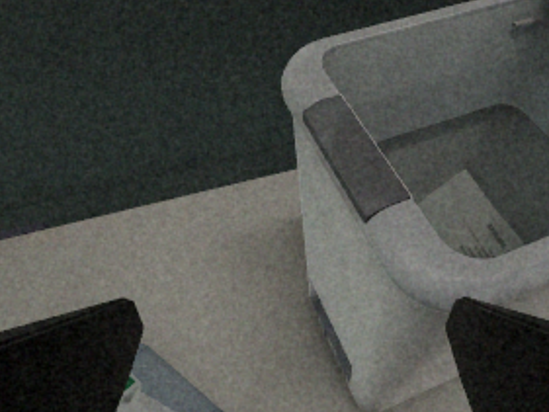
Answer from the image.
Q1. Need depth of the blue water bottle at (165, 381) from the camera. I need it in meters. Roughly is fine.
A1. Somewhere near 0.44 m.

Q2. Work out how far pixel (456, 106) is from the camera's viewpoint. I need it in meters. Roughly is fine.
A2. 0.35 m from the camera.

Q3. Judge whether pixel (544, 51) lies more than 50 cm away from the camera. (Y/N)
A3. N

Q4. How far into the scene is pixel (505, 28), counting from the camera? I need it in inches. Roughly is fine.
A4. 12 in, roughly.

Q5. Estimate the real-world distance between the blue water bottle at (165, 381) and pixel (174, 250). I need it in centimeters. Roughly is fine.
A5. Just about 19 cm.

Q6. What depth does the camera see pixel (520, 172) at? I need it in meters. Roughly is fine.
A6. Depth: 0.41 m.

